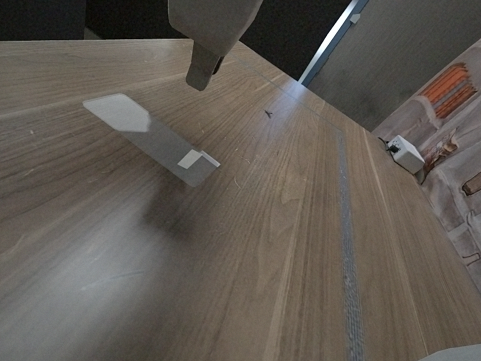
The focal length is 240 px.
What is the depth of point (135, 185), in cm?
21.3
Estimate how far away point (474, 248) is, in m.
0.45
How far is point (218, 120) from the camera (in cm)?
37.1
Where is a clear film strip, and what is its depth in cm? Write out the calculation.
Location: (129, 123)
Endpoints: (100, 97), (206, 176)
Size in the image = sqrt((206 - 100)**2 + (176 - 97)**2) = 132 px
True size ~ 15.2 cm
Distance = focal length * true size / size in the image = 240 * 15.2 / 132 = 27.6 cm
